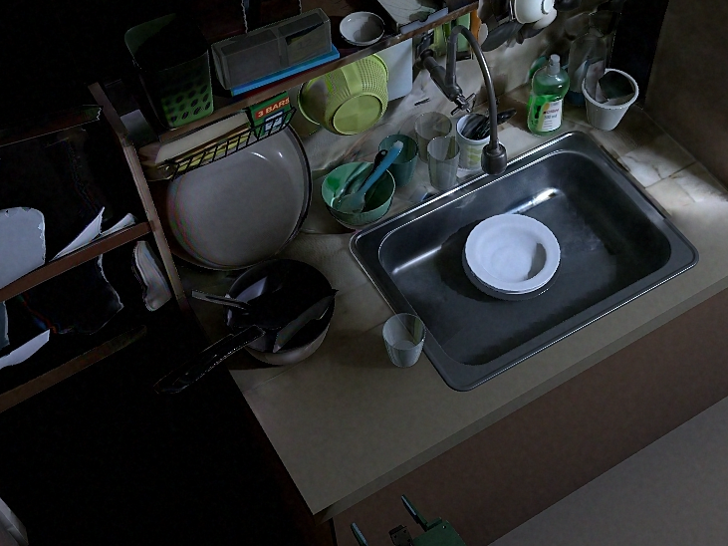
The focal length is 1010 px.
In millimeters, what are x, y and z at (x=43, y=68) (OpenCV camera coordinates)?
(-602, -385, 1908)

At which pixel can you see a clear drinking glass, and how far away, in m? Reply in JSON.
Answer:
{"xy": [404, 352], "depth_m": 1.890}

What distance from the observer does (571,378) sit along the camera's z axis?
2.001 meters

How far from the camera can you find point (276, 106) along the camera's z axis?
1774 mm

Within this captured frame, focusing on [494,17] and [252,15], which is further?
[494,17]

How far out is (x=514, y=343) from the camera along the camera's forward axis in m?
2.120

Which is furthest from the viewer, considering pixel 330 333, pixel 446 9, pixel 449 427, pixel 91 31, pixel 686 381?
pixel 686 381

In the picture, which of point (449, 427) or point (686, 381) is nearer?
point (449, 427)

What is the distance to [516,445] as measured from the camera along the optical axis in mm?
2193

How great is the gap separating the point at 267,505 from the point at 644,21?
62.21 inches

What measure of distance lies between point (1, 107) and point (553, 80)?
1.122 meters

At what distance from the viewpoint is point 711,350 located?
246.2cm

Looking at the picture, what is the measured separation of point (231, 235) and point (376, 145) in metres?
0.470

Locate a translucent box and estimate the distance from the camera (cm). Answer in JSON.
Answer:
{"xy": [254, 54], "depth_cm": 161.9}

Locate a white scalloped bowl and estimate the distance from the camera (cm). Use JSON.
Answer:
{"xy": [530, 263], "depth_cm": 220.9}

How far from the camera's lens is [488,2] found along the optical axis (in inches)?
82.53

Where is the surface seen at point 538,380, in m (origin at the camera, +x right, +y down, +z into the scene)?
(0.336, 0.206, 1.935)

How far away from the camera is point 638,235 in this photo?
2198 mm

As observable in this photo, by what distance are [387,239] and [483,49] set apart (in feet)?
1.501

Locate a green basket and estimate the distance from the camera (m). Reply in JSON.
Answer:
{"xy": [165, 89], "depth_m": 1.536}

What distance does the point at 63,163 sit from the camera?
1686mm
